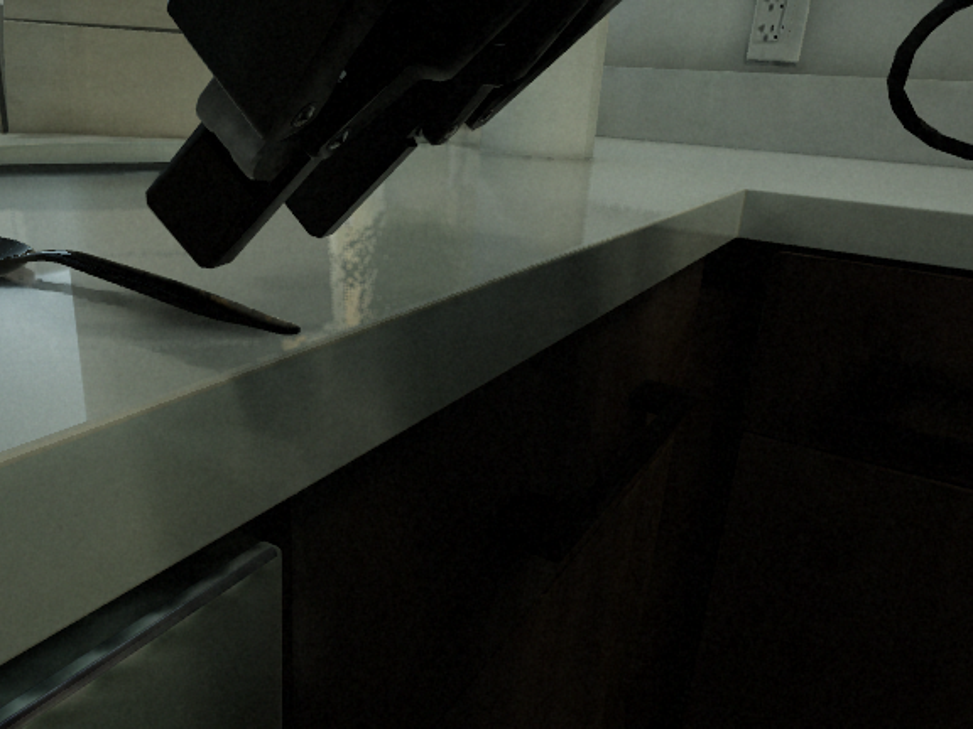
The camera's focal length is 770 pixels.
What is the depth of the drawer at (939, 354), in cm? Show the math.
Physical span ≈ 14.9 cm
Opposite edges: (916, 472), (956, 276)
Span in the image = sqrt((956 - 916)^2 + (472 - 276)^2) = 200 px
Distance from the camera = focal length * physical span / span in the image = 770 * 14.9 / 200 = 57.4 cm
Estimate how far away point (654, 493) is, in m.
0.614
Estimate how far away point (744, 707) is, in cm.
71.4
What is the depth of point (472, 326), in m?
0.252
